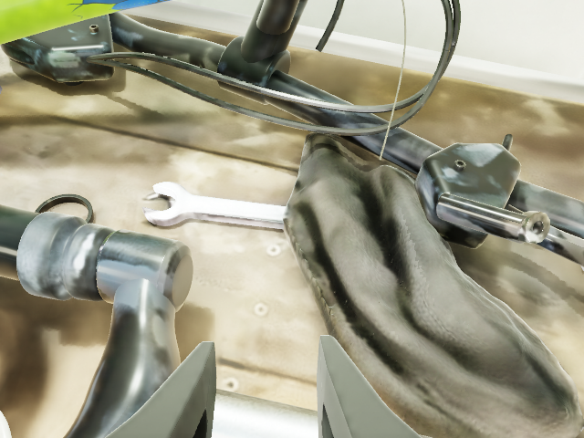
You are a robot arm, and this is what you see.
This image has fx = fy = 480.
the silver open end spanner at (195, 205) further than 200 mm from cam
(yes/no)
yes
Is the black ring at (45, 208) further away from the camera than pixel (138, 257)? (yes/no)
yes
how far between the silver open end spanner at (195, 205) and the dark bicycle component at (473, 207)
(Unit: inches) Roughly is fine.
About 6 in apart.
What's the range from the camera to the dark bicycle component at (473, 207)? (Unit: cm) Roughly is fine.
The depth is 25 cm.
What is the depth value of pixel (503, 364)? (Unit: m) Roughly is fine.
0.23 m from the camera.
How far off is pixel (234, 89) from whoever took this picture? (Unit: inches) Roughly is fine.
Approximately 13 in.
